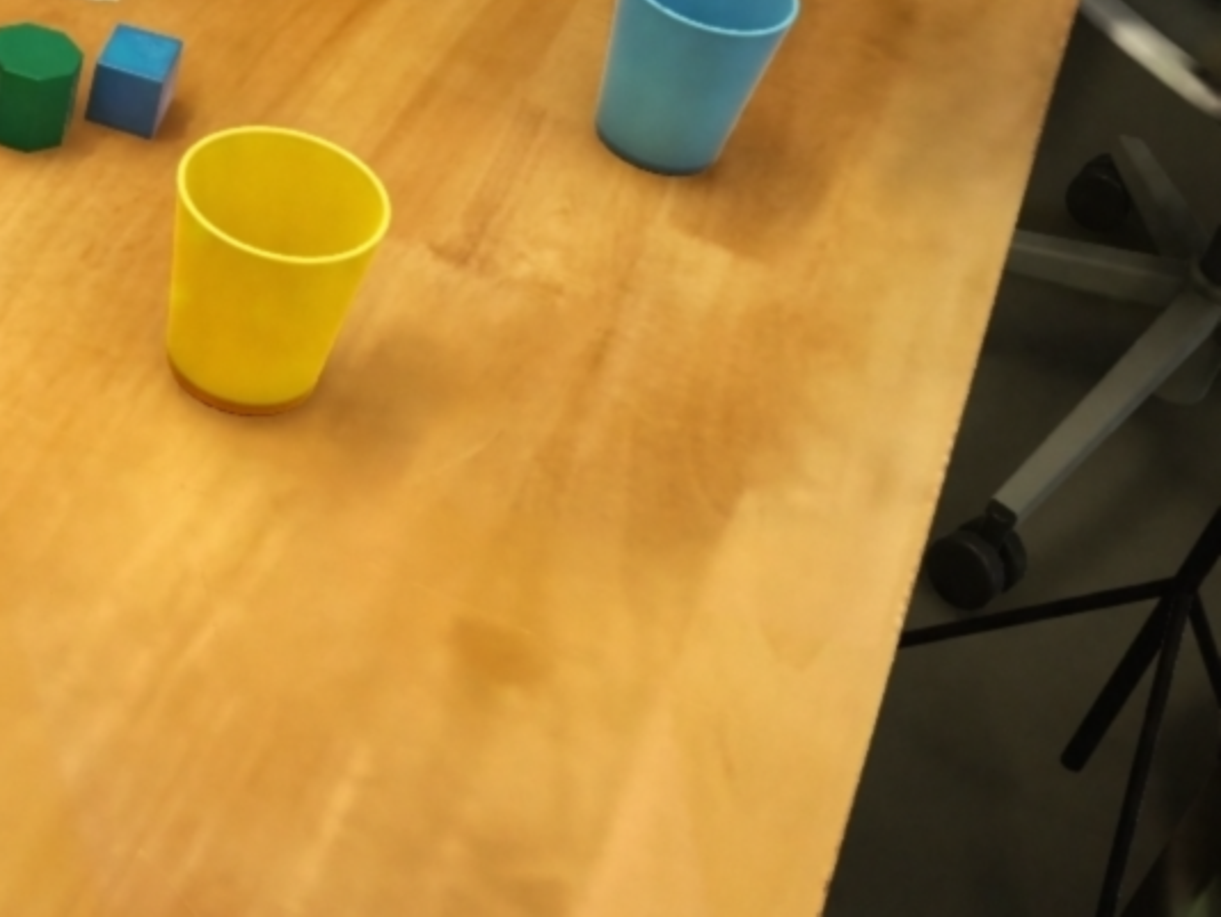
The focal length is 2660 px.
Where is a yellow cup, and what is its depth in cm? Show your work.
Location: (302, 211)
Edge pixels: (270, 415), (287, 130)
Size in the image = sqrt((287 - 270)^2 + (415 - 130)^2) = 286 px
True size ≈ 10.6 cm
Depth = focal length * true size / size in the image = 2660 * 10.6 / 286 = 98.6 cm
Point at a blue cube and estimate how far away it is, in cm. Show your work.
Location: (126, 62)
Edge pixels: (120, 129), (148, 30)
Size in the image = sqrt((148 - 120)^2 + (129 - 30)^2) = 103 px
True size ≈ 4.4 cm
Depth = focal length * true size / size in the image = 2660 * 4.4 / 103 = 113.6 cm
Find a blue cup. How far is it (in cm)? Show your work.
Location: (655, 113)
Edge pixels: (612, 18), (754, 89)
Size in the image = sqrt((754 - 612)^2 + (89 - 18)^2) = 159 px
True size ≈ 6.8 cm
Depth = focal length * true size / size in the image = 2660 * 6.8 / 159 = 113.8 cm
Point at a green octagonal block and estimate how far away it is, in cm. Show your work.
Location: (35, 85)
Edge pixels: (15, 150), (39, 25)
Size in the image = sqrt((39 - 15)^2 + (150 - 25)^2) = 127 px
True size ≈ 5.2 cm
Depth = focal length * true size / size in the image = 2660 * 5.2 / 127 = 108.9 cm
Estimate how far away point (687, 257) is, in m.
1.121
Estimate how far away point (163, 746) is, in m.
0.853
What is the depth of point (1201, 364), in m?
2.271
